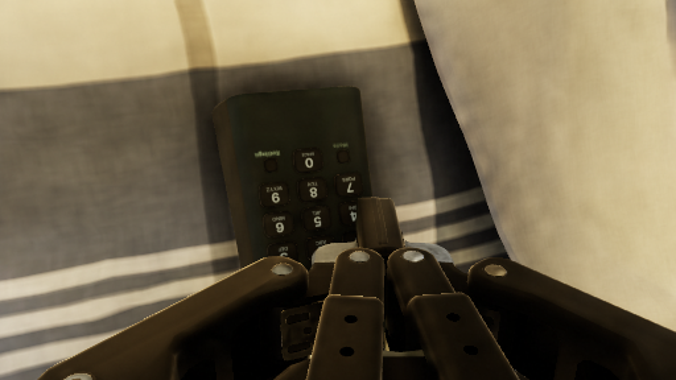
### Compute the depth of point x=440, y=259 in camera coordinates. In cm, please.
approximately 13.3 cm

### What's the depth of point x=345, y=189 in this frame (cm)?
approximately 17.2 cm

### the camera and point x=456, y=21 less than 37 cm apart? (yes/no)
yes

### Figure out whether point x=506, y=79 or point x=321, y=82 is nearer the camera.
point x=506, y=79

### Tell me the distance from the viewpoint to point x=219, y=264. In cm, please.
approximately 17.7 cm

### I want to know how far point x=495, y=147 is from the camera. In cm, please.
approximately 16.9 cm

